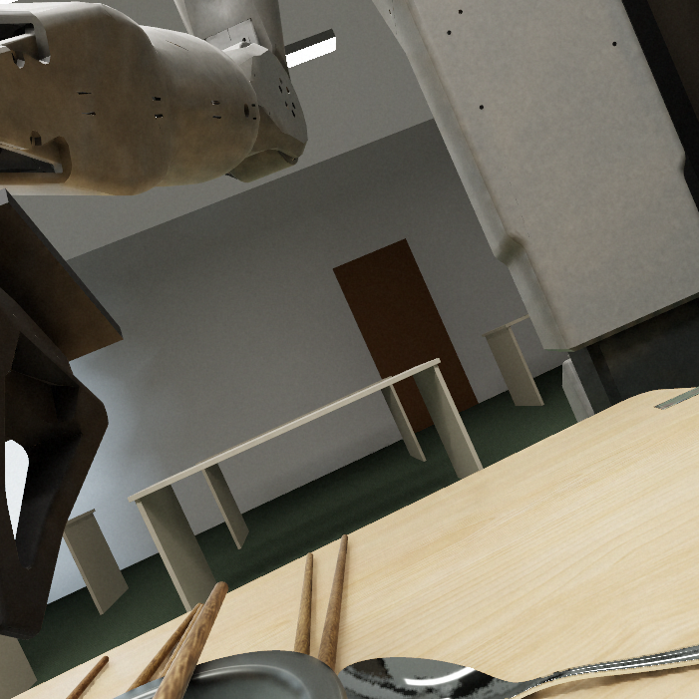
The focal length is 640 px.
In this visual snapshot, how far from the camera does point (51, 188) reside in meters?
0.33

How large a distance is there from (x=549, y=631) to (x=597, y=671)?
4.3cm

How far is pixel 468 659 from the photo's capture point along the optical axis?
0.21 meters

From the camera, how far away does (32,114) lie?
0.28m

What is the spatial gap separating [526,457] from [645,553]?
0.25 metres

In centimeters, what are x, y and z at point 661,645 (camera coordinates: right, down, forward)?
(8.9, 8.4, 16.8)

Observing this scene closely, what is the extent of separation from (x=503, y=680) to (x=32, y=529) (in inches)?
5.47

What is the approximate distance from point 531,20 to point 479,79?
0.237 ft

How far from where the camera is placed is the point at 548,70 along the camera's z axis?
0.61 meters

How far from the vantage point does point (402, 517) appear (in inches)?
18.30

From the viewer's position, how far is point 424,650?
23.4 cm

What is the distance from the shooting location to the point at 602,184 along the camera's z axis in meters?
0.60

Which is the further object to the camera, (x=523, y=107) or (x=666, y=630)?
(x=523, y=107)

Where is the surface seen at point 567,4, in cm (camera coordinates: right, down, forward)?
(20.9, -32.2, 60.9)

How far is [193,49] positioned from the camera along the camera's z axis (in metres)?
0.46
